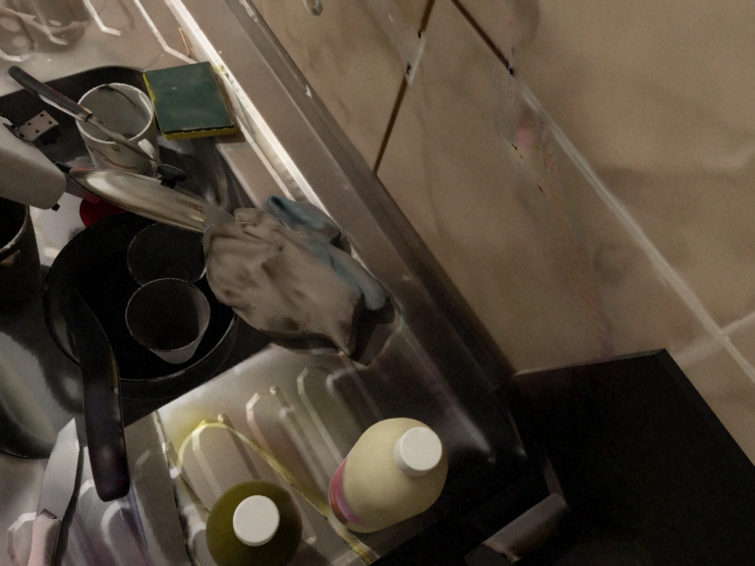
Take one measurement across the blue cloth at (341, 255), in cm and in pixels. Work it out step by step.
Physical size ≈ 17.6 cm
Edge pixels: (284, 197), (386, 302)
Apparent size = sqrt((386 - 284)^2 + (302 - 197)^2) = 146 px
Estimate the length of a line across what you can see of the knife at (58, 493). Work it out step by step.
Physical size ≈ 3.0 cm
Edge pixels: (41, 489), (72, 496)
Apparent size = sqrt((72 - 41)^2 + (496 - 489)^2) = 32 px
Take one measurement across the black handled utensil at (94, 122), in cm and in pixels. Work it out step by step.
Physical size ≈ 22.1 cm
Edge pixels: (8, 69), (154, 159)
Apparent size = sqrt((154 - 8)^2 + (159 - 69)^2) = 172 px
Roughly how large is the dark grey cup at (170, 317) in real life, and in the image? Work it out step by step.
Physical size ≈ 9.1 cm
Edge pixels: (131, 296), (203, 335)
Apparent size = sqrt((203 - 131)^2 + (335 - 296)^2) = 82 px
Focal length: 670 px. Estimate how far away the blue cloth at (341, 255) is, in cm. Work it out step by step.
Depth = focal length * physical size / apparent size = 670 * 17.6 / 146 = 80.8 cm
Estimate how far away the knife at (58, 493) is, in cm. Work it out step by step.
Depth = focal length * physical size / apparent size = 670 * 3.0 / 32 = 62.8 cm
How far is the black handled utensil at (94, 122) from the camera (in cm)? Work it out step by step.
Depth = focal length * physical size / apparent size = 670 * 22.1 / 172 = 86.1 cm
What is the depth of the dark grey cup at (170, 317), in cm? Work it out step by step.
Depth = focal length * physical size / apparent size = 670 * 9.1 / 82 = 74.4 cm
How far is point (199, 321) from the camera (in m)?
0.790
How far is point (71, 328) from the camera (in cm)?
70.1
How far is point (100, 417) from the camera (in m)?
0.629
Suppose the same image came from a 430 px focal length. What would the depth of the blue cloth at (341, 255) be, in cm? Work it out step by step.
Depth = focal length * physical size / apparent size = 430 * 17.6 / 146 = 51.8 cm
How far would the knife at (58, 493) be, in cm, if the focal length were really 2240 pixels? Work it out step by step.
Depth = focal length * physical size / apparent size = 2240 * 3.0 / 32 = 210.0 cm
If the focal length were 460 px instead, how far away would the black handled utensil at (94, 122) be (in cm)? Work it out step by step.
Depth = focal length * physical size / apparent size = 460 * 22.1 / 172 = 59.1 cm
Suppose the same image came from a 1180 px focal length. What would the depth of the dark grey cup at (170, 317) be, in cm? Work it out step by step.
Depth = focal length * physical size / apparent size = 1180 * 9.1 / 82 = 131.0 cm
